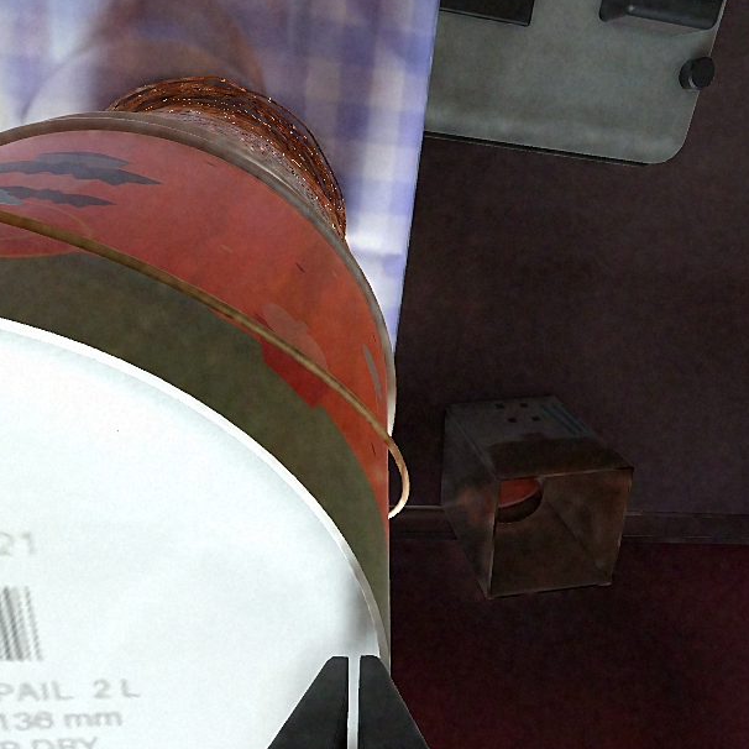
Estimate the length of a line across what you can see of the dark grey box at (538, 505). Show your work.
True size ≈ 39.3 cm
Endpoints: (530, 398), (545, 593)
Size in the image = √((545 − 530)² + (593 − 398)²) = 196 px
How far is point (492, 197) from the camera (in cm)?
116.8
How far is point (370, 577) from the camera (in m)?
0.099
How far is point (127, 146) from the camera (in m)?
0.163
